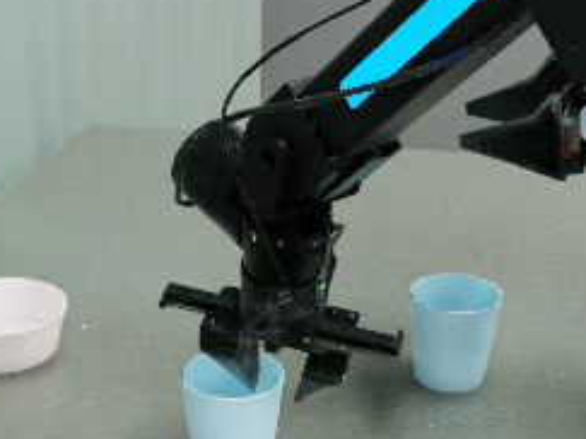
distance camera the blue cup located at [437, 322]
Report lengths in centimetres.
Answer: The blue cup located at [437, 322] lies at roughly 107.3 centimeters from the camera.
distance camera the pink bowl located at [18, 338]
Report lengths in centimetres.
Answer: The pink bowl located at [18, 338] lies at roughly 109.7 centimeters from the camera.
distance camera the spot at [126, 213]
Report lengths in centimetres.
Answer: The spot at [126, 213] lies at roughly 149.4 centimeters from the camera.
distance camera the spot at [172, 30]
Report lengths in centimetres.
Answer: The spot at [172, 30] lies at roughly 234.9 centimeters from the camera.
